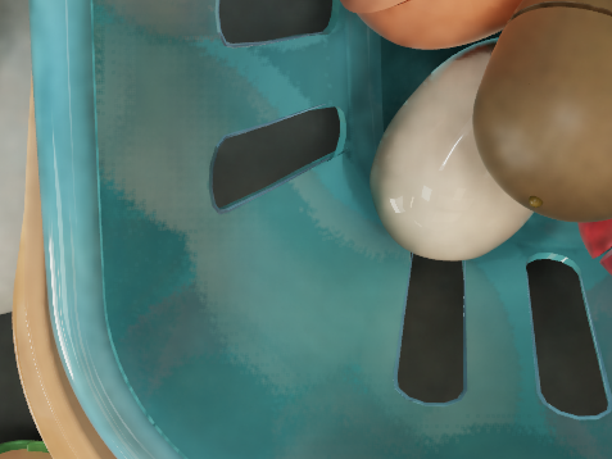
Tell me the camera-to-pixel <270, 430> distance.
Approx. 16.7 cm
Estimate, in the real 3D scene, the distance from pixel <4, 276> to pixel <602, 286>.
Approx. 15.0 cm
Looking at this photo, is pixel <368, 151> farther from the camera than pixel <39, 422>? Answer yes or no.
Yes
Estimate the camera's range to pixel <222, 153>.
Approx. 27.0 cm
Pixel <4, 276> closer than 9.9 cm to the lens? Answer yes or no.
No
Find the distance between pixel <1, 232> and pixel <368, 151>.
Approx. 10.0 cm
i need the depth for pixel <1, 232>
Approx. 22.1 cm
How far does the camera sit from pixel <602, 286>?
Approx. 23.3 cm
